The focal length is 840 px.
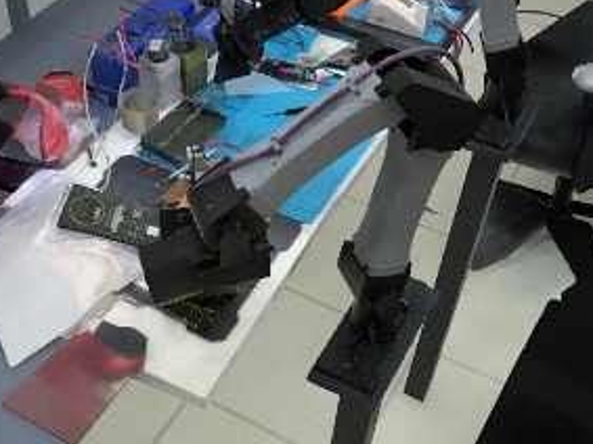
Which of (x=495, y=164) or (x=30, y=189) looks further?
(x=495, y=164)

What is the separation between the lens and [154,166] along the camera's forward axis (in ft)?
4.497

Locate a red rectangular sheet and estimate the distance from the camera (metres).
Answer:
[93, 378], 1.067 metres

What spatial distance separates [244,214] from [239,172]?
4.4 centimetres

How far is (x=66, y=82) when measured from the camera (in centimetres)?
142.3

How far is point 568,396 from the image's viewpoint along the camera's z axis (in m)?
1.512

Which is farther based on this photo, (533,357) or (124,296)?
(533,357)

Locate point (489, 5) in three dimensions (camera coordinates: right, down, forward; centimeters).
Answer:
(29.7, -33.7, 135.4)

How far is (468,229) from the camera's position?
1.688 metres

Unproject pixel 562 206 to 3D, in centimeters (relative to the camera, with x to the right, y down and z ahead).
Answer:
(76.1, -4.4, 251.6)

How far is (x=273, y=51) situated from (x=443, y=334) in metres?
0.743

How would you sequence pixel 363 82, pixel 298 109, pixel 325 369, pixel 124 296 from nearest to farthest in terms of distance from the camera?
pixel 363 82, pixel 325 369, pixel 124 296, pixel 298 109

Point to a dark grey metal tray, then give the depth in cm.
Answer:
(202, 116), 144.4 cm

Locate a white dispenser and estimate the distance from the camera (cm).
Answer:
(411,24), 163.2 cm

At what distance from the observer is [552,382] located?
153.5 centimetres

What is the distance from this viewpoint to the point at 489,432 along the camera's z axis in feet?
4.780

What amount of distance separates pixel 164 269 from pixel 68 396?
0.272m

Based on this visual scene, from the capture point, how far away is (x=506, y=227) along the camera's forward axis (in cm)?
244.1

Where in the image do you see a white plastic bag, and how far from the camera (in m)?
(51, 292), 1.129 m

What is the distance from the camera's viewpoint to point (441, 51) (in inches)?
34.21

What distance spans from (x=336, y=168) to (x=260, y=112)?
193mm
